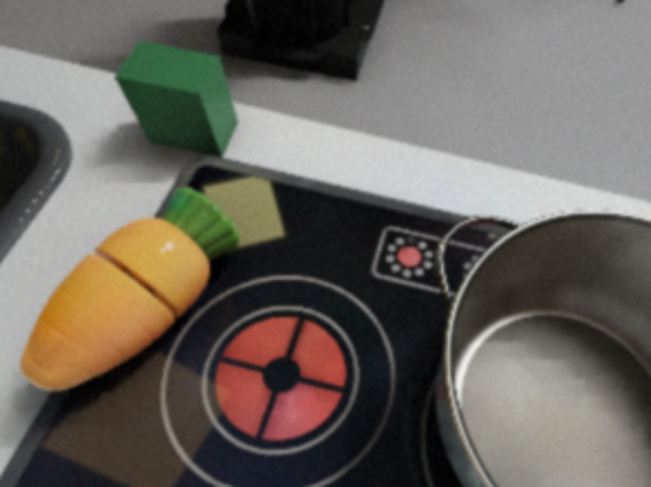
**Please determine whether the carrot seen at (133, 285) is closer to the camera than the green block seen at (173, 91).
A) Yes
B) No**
A)

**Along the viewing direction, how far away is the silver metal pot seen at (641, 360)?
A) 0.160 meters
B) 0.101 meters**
A)

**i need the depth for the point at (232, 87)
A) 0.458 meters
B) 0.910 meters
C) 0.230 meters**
A)

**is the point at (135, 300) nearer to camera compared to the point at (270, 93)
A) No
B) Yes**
B)

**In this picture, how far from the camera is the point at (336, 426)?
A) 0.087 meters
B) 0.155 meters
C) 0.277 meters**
B)

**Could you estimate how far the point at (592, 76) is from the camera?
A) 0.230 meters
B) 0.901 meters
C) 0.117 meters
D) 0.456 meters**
D)

